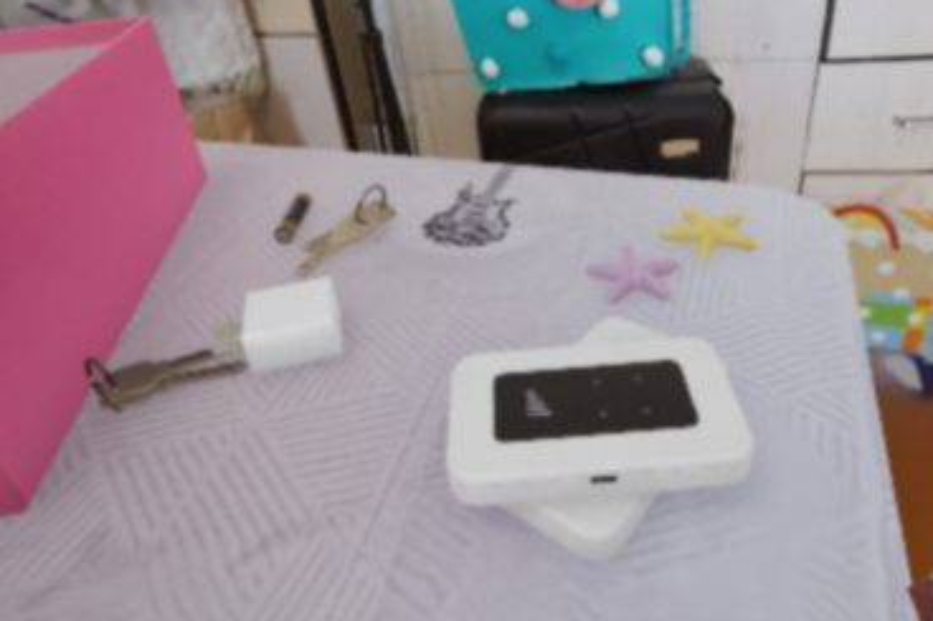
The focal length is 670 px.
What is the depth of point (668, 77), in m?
0.912
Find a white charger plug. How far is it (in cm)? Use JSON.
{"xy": [295, 323], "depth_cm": 28.0}
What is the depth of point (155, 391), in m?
0.278
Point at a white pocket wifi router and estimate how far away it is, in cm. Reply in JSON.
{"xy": [495, 447], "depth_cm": 20.9}
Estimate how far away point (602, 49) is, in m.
0.872
